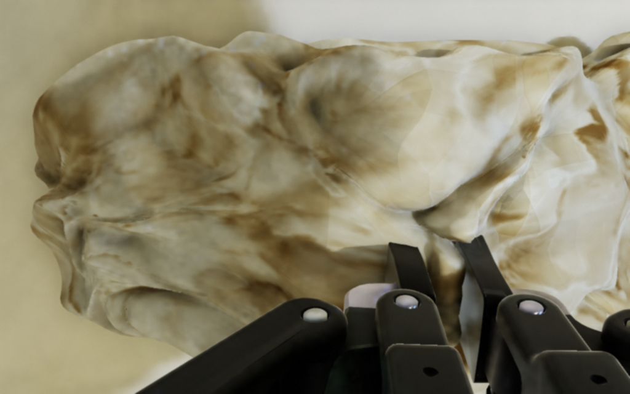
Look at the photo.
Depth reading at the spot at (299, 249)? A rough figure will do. 0.18 m
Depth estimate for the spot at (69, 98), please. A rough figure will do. 0.18 m
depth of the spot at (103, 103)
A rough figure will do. 0.18 m
